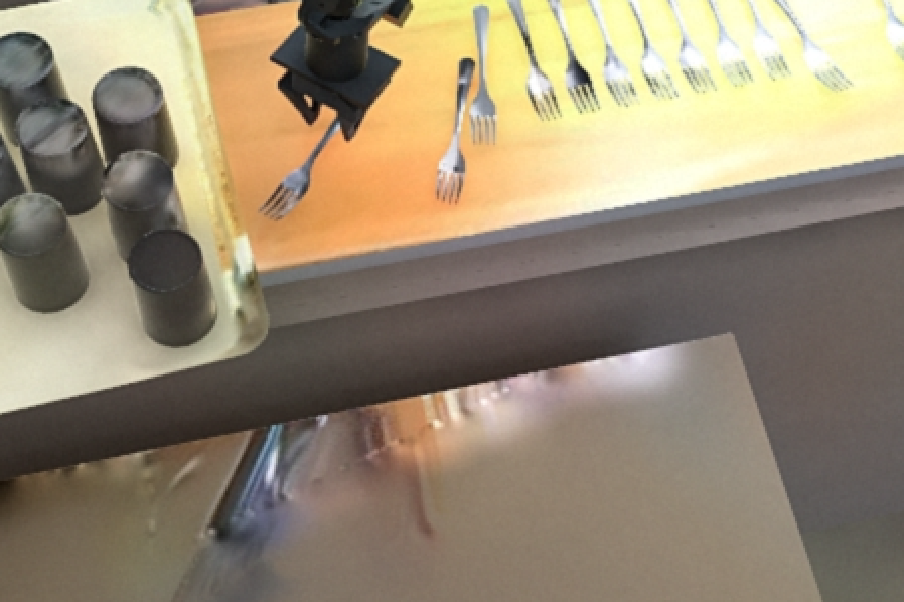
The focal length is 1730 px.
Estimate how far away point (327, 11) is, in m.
1.493
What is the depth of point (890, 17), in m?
1.798
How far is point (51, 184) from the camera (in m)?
1.580
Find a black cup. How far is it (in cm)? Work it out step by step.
Location: (186, 280)
Endpoints: (134, 297), (209, 278)
Apparent size = √((209 − 134)² + (297 − 278)²) = 77 px
True size ≈ 6.6 cm
Depth = focal length × true size ÷ apparent size = 1730 × 6.6 ÷ 77 = 148.3 cm
